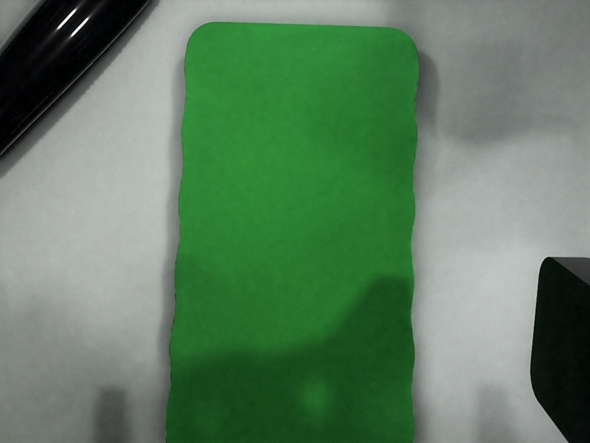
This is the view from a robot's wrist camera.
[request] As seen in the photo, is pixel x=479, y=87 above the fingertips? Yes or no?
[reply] Yes
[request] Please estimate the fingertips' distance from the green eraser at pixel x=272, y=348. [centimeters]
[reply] 3.7 cm
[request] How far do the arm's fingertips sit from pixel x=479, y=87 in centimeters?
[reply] 9.5 cm
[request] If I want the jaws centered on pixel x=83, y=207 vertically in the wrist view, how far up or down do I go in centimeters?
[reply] 0.2 cm up
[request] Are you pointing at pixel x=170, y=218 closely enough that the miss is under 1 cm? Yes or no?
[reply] No
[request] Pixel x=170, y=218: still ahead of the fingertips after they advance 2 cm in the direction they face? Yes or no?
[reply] Yes
